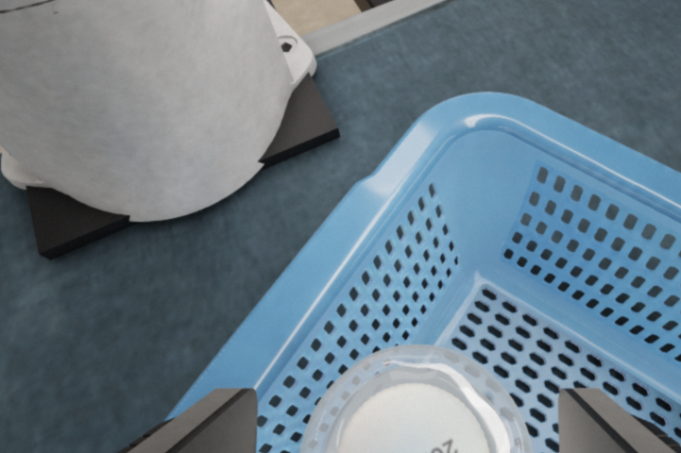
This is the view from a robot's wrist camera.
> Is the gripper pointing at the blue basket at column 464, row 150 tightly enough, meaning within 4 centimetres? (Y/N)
N
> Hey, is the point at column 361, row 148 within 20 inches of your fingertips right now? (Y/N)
Y
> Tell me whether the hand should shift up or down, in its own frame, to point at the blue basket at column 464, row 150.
The gripper should go up.
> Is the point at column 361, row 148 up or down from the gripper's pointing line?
The gripper should go up.
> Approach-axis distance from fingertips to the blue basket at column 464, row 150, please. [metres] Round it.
0.11 metres in the pointing direction.
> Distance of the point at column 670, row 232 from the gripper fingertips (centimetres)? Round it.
It measures 14 centimetres.
